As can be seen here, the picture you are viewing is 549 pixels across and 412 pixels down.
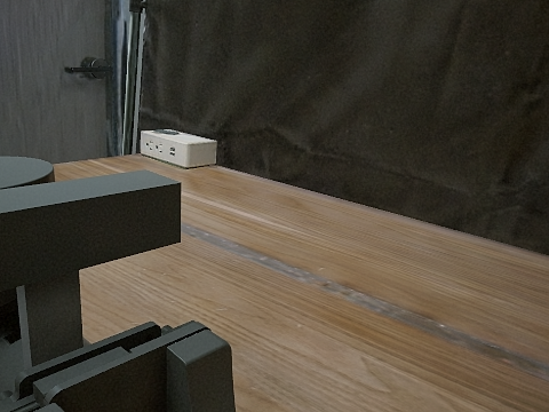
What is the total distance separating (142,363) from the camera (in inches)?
6.41

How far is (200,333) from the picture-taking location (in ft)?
0.583

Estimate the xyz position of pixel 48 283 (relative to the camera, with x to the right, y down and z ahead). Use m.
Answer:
(-0.083, 0.028, 0.180)

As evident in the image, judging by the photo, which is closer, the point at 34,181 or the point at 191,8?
the point at 34,181

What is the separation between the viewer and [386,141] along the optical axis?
714 millimetres

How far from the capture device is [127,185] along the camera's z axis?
18.2 cm

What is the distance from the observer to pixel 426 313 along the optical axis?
43.2cm

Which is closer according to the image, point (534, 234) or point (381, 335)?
point (381, 335)

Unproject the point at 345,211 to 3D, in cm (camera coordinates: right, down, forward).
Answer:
(10.2, 0.7, 70.2)

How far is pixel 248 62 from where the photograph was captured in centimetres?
86.6

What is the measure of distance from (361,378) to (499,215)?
38.6 centimetres

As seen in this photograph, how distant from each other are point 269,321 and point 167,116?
742 mm

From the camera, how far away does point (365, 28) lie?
0.705 m

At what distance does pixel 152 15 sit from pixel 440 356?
0.921m

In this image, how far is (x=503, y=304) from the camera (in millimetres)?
458

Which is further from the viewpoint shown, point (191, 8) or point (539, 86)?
point (191, 8)

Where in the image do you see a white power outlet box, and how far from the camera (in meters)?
(170, 153), 0.881 meters

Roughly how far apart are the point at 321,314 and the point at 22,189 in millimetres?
294
